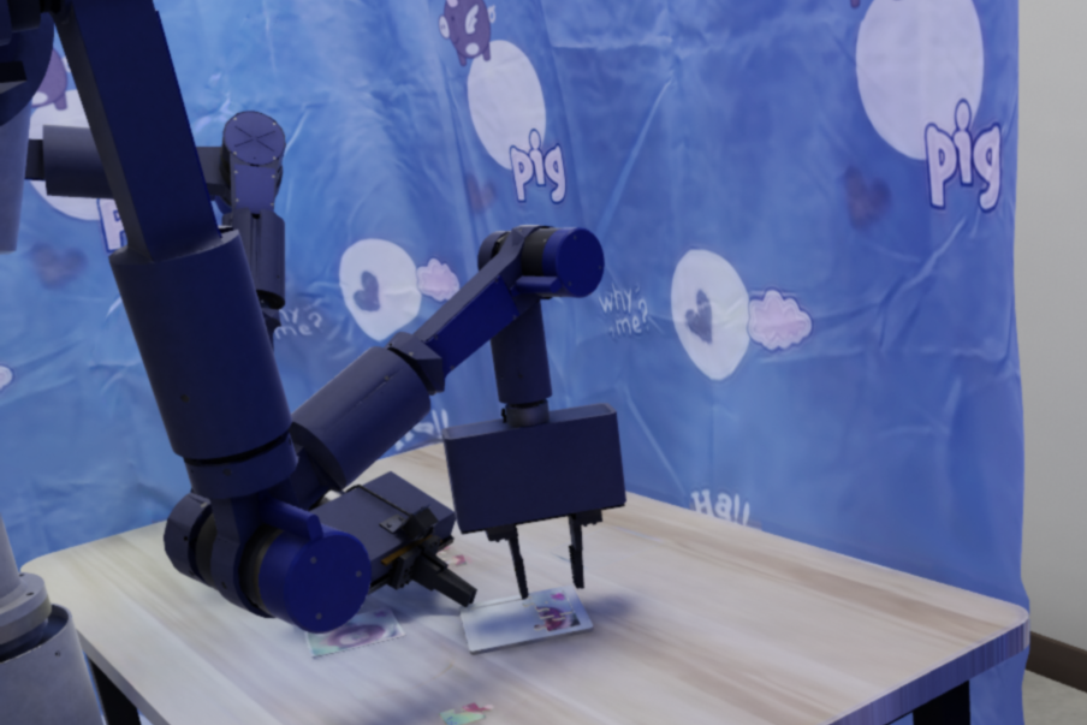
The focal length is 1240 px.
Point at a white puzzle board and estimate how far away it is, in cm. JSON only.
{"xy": [491, 620], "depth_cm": 113.5}
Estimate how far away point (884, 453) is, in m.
1.100
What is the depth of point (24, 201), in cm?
140.4
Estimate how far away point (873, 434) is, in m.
1.105
